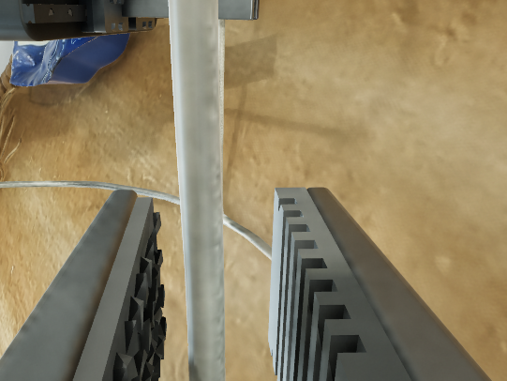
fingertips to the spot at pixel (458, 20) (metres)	right: 0.11, up: 0.03 and forward: 0.18
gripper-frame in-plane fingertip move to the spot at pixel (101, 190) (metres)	left: 0.08 and down: 0.10
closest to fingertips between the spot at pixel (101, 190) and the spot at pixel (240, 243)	spot at pixel (240, 243)
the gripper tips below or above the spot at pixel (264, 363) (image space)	above
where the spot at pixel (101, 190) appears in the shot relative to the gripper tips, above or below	above
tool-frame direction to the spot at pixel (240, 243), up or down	down
